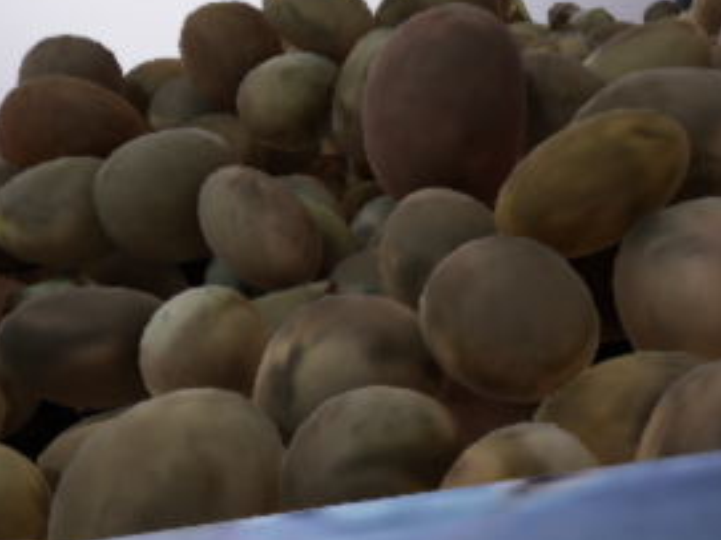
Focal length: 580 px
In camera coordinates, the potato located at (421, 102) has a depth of 14.9 cm.
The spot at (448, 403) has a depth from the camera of 13.7 cm.
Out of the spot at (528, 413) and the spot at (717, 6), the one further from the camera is the spot at (717, 6).
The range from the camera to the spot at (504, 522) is 4.6 cm.
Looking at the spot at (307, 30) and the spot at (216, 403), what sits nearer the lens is the spot at (216, 403).
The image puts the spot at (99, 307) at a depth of 15.5 cm.
